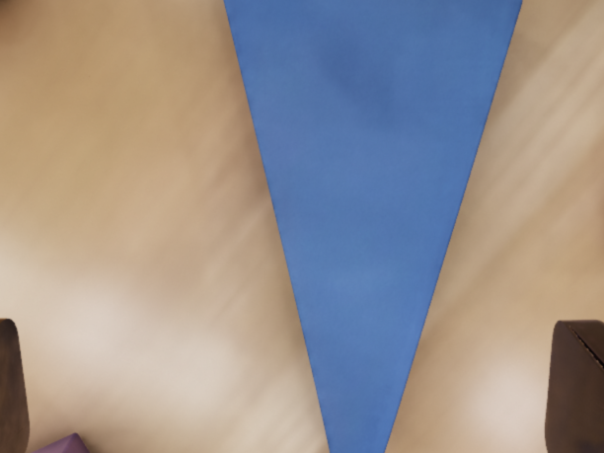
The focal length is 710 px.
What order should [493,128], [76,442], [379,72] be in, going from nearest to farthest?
[379,72], [493,128], [76,442]

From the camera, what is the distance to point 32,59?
20.2cm

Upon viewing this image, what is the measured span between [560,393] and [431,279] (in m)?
0.077

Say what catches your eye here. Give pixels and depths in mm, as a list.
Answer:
- blue triangular block [388,120]: 167 mm

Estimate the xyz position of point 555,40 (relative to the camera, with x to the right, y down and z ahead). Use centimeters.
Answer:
(7.1, -5.2, 19.8)

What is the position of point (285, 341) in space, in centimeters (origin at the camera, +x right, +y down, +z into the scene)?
(-0.5, 3.6, 22.1)

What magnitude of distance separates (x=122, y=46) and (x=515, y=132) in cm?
11.4

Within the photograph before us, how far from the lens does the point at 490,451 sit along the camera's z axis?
229 millimetres

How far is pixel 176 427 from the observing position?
22.8 centimetres

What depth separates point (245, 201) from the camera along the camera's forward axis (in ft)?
0.690

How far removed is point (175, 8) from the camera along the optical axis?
19.8cm

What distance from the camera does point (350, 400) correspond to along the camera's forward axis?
0.184 metres

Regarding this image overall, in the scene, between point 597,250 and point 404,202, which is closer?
point 404,202

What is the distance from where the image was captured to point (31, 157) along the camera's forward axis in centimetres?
20.8

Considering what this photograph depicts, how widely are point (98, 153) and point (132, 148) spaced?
1.0cm

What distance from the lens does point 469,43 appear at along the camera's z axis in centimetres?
16.3

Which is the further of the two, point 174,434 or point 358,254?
point 174,434

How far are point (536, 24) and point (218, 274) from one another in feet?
0.381
